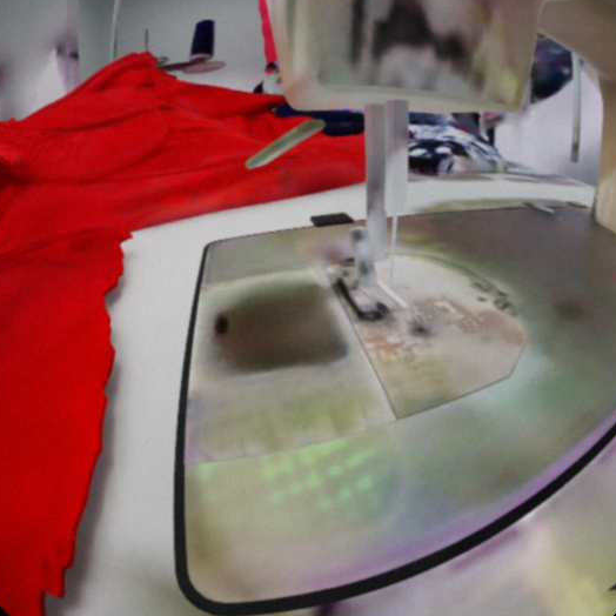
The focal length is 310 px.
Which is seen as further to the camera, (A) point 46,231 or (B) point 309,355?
(A) point 46,231

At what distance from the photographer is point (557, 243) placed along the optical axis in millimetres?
150

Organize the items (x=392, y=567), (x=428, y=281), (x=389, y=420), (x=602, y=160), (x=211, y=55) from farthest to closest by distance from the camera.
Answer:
(x=211, y=55)
(x=602, y=160)
(x=428, y=281)
(x=389, y=420)
(x=392, y=567)

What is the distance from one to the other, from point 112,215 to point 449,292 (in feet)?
0.916

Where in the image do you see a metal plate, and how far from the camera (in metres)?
(246, 353), 0.092 metres

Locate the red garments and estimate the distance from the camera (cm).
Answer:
(120,82), 34.2 cm

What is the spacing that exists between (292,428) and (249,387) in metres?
0.018

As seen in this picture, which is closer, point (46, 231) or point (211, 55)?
point (46, 231)

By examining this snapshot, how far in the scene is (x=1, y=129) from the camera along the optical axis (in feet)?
0.653

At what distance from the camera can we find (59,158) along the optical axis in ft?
0.756

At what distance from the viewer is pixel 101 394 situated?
0.068 metres

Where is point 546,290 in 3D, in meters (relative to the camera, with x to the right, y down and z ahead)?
(0.105, -0.006, 0.108)

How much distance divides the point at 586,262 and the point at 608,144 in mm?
160

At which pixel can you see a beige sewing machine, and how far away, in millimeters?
(514, 402), 67 millimeters

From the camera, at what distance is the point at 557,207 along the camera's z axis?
0.740ft

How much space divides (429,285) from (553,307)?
5.5cm

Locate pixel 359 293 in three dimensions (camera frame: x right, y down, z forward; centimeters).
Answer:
(2.0, -0.6, 11.7)

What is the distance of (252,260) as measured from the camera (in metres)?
0.150

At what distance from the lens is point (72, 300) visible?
105mm

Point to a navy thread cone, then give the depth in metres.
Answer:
(205, 41), 0.450 metres

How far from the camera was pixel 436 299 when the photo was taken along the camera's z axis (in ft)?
0.359
